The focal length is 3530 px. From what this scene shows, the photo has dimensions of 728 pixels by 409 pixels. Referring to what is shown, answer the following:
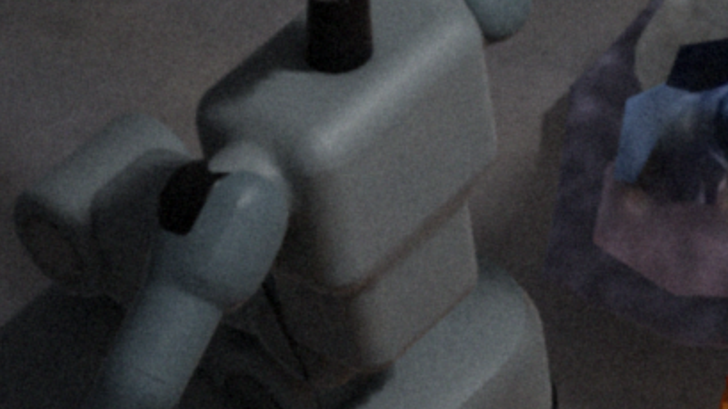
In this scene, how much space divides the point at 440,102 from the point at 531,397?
582 mm

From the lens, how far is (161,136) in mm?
4267

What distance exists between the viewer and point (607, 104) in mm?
4770

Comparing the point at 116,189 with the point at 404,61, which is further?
the point at 116,189

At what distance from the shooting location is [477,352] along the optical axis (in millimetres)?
4175

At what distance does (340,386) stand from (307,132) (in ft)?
1.740

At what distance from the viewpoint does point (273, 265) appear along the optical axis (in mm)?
3811

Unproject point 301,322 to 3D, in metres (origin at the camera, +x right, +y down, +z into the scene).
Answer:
(-0.069, 0.132, 3.931)

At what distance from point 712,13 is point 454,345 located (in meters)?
0.586

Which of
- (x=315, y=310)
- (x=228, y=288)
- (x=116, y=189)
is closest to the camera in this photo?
(x=228, y=288)

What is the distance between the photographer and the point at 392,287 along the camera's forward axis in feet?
12.671

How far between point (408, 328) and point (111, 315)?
528 mm

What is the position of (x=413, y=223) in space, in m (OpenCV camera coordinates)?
(0.054, 0.020, 3.815)

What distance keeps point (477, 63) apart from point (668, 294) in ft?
2.496

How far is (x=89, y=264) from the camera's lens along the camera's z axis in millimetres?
4203

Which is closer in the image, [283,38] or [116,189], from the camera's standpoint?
[283,38]

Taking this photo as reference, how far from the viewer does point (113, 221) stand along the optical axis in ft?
13.665

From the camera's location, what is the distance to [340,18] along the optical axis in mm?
3678

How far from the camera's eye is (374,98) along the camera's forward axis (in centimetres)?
370.8

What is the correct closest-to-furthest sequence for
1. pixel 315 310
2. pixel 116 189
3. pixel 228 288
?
1. pixel 228 288
2. pixel 315 310
3. pixel 116 189

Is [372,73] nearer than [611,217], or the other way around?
[372,73]

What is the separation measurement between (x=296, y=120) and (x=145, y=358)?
0.973 feet

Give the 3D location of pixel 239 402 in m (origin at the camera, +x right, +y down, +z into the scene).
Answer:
(-0.146, 0.233, 4.147)
